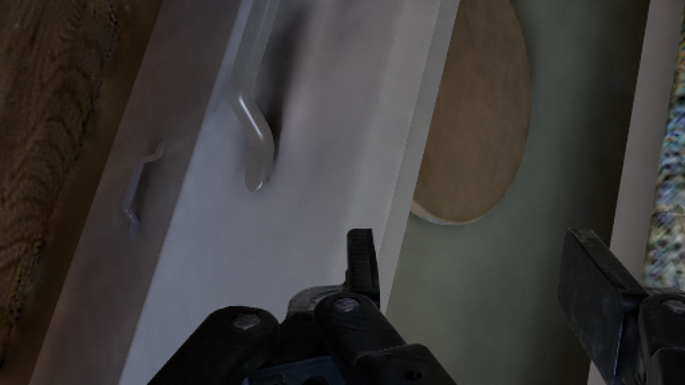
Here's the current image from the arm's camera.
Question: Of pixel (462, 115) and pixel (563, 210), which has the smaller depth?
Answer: Pixel (462, 115).

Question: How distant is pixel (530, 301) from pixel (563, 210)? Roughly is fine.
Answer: About 9 cm.

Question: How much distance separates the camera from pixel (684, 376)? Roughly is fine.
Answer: About 9 cm.

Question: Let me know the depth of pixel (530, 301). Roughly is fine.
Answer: About 52 cm.

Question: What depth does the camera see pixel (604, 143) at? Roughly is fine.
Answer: About 61 cm.

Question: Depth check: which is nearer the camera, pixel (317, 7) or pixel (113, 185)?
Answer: Pixel (317, 7).

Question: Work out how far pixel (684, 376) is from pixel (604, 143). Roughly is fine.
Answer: About 55 cm.

